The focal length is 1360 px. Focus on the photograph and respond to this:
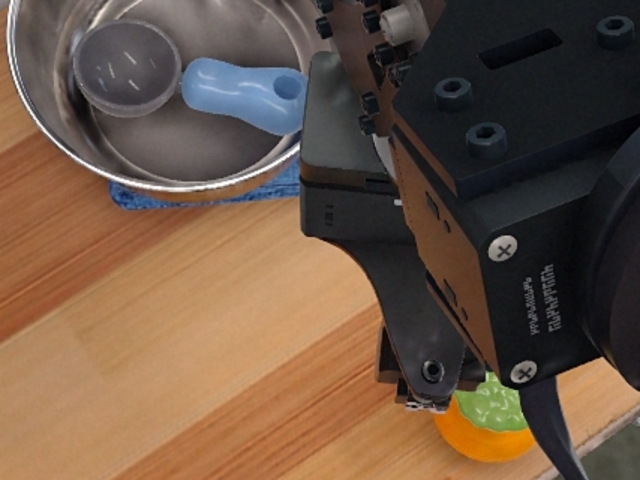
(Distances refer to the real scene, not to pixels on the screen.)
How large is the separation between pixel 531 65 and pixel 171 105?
1.007 ft

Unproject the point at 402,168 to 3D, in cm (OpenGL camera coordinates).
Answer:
(1.2, 1.0, -19.2)

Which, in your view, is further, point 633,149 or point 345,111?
point 345,111

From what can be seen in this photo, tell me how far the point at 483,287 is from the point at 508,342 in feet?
0.036

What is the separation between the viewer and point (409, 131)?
18.0 centimetres

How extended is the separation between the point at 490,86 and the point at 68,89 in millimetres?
316

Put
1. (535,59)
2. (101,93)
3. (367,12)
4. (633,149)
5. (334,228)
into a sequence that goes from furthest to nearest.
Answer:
(101,93) > (334,228) > (367,12) > (535,59) > (633,149)

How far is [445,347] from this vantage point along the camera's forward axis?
324 millimetres

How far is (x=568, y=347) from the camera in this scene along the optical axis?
18.1 cm

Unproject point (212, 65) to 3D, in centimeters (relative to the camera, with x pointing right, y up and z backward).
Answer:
(-3.7, 5.9, -46.0)

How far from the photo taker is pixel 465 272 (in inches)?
6.98

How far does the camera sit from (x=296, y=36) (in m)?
0.487

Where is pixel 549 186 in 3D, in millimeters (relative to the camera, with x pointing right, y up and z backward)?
(29, 7, -169)

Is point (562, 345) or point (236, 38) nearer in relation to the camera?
point (562, 345)

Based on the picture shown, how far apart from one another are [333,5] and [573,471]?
0.372ft

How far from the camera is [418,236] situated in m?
0.199

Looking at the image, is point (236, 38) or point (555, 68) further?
point (236, 38)

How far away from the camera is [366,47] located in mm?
256

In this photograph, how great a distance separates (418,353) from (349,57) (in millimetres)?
81

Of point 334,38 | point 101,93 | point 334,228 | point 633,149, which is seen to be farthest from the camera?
point 101,93

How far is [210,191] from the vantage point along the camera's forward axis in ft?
1.431

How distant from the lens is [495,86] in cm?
18.2

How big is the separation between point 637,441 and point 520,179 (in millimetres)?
847
